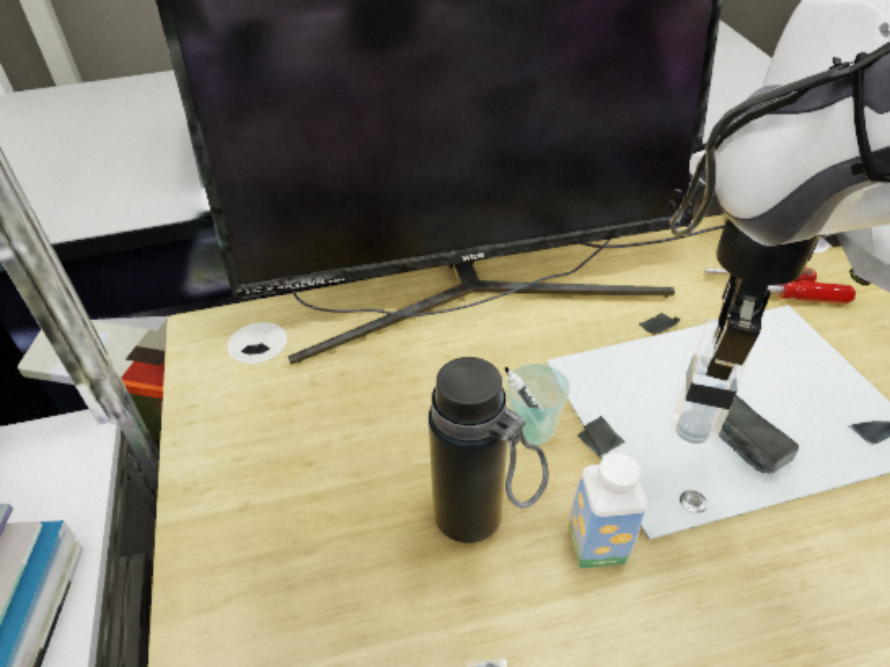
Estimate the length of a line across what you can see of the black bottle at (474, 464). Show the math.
True size: about 12.0 cm
Edges: (430, 464), (547, 464)
Size in the image = 547 - 430 = 117 px
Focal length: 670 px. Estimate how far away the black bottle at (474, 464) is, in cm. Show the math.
Distance from the camera = focal length * true size / size in the image = 670 * 12.0 / 117 = 68.7 cm
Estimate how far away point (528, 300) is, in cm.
106.9
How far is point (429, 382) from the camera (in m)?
0.953
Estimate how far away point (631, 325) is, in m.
1.016
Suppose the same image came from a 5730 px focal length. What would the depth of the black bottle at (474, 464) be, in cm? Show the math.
Distance from the camera = focal length * true size / size in the image = 5730 * 12.0 / 117 = 587.7 cm
